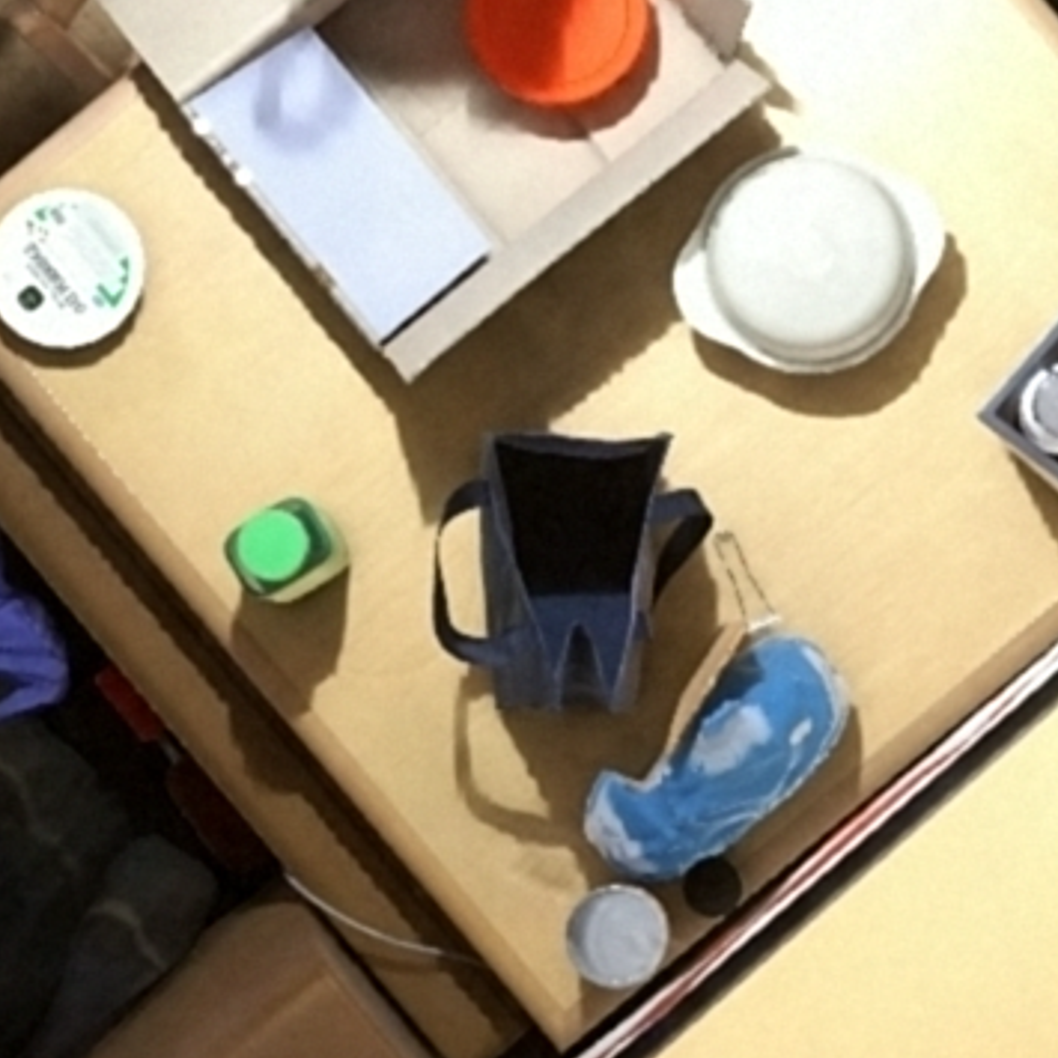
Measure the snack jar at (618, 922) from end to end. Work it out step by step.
Physical size ≈ 8.5 cm
Edge pixels: (618, 885), (618, 988)
Apparent size = 988 - 885 = 103 px
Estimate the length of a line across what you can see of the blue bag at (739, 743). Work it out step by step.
Physical size ≈ 25.1 cm
Edge pixels: (608, 863), (828, 664)
Apparent size = sqrt((828 - 608)^2 + (863 - 664)^2) = 297 px
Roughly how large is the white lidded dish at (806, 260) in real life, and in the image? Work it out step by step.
Physical size ≈ 18.5 cm
Edge pixels: (701, 259), (917, 259)
Apparent size = 917 - 701 = 216 px
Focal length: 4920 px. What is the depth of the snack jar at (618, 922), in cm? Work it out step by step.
Distance from the camera = focal length * physical size / apparent size = 4920 * 8.5 / 103 = 406.0 cm
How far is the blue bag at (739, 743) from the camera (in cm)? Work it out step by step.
Distance from the camera = focal length * physical size / apparent size = 4920 * 25.1 / 297 = 415.8 cm
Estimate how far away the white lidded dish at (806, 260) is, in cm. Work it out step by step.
Distance from the camera = focal length * physical size / apparent size = 4920 * 18.5 / 216 = 421.4 cm
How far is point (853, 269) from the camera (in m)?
4.18
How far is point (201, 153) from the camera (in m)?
4.32
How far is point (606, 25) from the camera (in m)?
4.26
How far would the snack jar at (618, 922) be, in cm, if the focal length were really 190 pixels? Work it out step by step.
Distance from the camera = focal length * physical size / apparent size = 190 * 8.5 / 103 = 15.7 cm
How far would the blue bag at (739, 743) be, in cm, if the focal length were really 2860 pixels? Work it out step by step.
Distance from the camera = focal length * physical size / apparent size = 2860 * 25.1 / 297 = 241.7 cm
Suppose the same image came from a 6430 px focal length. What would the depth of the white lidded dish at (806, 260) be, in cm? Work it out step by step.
Distance from the camera = focal length * physical size / apparent size = 6430 * 18.5 / 216 = 550.7 cm
